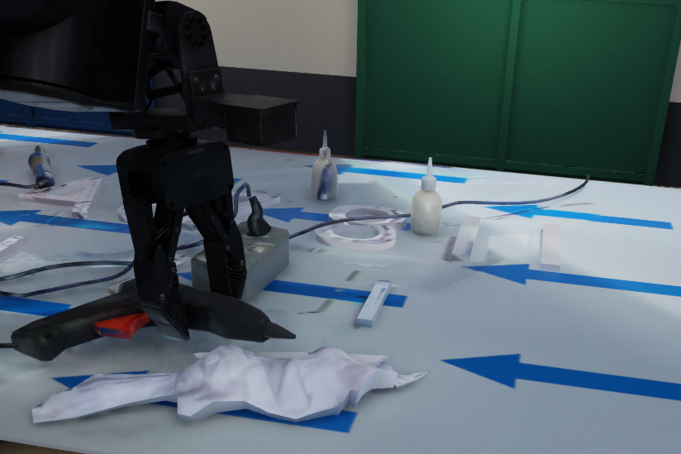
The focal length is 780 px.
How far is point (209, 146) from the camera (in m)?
0.660
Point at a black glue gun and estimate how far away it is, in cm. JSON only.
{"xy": [40, 346], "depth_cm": 65.3}
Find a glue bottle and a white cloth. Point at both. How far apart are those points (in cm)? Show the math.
Glue bottle: at (420, 210), depth ~ 103.1 cm
White cloth: at (224, 386), depth ~ 64.1 cm
Gap across the image ~ 25.4 cm
Depth gap = 103.1 - 64.1 = 39.0 cm
Total distance = sqrt(gap across the image**2 + depth gap**2) = sqrt(25.4**2 + 39.0**2) = 46.5 cm
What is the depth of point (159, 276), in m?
0.651
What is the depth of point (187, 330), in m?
0.684
